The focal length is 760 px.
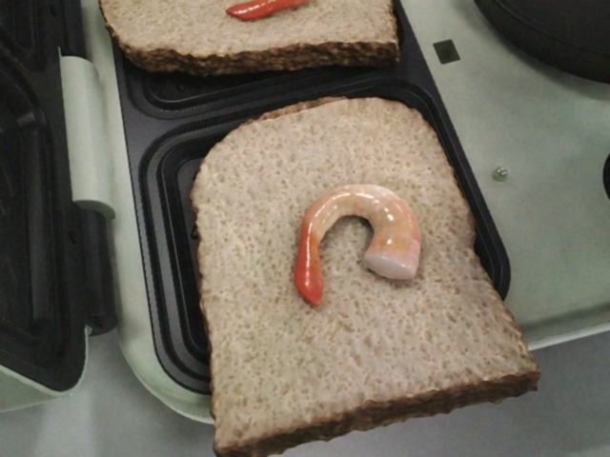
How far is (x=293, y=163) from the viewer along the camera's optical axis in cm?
29.6

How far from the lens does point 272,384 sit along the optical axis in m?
0.247

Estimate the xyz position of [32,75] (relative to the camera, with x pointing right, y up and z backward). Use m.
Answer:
(-0.104, 0.059, -0.291)

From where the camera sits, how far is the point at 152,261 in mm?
295

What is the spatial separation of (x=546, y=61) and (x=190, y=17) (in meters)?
0.157

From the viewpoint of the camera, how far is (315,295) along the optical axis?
259 millimetres

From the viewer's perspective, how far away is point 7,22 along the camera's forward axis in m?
0.301

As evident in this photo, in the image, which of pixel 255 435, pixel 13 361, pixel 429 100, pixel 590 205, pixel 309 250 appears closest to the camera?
pixel 13 361

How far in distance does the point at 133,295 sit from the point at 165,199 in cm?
4.3

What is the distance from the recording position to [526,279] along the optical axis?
0.278 meters

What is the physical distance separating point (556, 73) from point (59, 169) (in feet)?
0.683

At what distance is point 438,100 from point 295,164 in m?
0.072

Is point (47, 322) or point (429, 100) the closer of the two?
point (47, 322)

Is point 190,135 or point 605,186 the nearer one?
point 605,186

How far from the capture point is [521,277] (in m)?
0.279

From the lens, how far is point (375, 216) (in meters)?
0.269

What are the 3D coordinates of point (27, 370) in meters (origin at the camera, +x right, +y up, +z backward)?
(-0.079, -0.041, -0.216)

